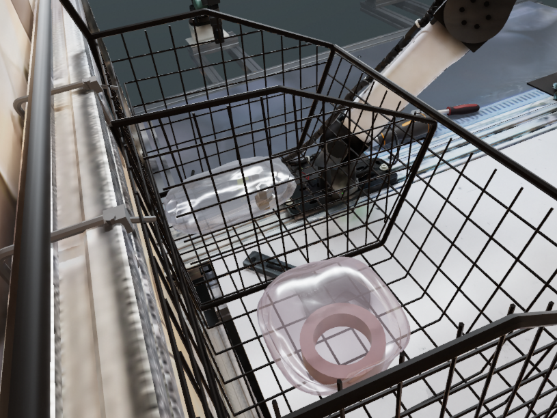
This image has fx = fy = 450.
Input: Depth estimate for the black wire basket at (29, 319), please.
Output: about 5.1 cm
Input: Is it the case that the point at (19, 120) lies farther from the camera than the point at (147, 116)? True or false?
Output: true
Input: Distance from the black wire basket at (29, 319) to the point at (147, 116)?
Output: about 12.1 cm
